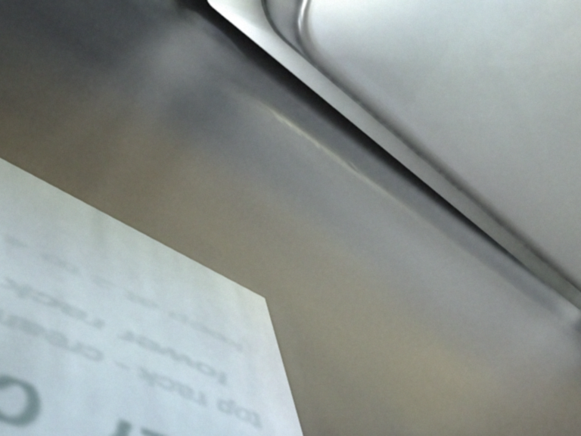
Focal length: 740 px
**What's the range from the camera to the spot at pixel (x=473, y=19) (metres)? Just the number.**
0.470

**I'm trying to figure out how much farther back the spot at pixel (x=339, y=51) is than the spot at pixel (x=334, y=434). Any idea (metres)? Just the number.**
0.233

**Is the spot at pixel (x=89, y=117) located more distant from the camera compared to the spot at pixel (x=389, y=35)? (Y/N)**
N

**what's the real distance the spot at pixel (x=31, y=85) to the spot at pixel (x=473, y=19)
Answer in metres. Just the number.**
0.308

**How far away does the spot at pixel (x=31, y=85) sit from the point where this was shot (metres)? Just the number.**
0.256

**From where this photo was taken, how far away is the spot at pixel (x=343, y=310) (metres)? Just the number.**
0.309

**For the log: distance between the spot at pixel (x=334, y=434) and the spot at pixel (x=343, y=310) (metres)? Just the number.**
0.083

